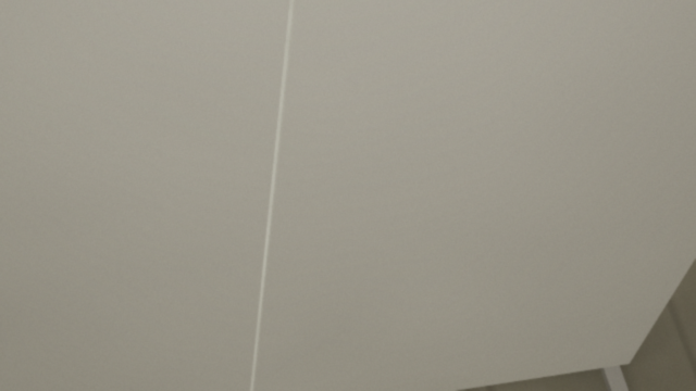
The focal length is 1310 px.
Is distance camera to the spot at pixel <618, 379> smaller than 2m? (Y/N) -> N
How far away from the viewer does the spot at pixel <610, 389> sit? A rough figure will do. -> 3.0m
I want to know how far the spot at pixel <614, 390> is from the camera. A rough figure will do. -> 3.0m
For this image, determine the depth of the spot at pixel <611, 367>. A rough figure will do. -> 3.0m
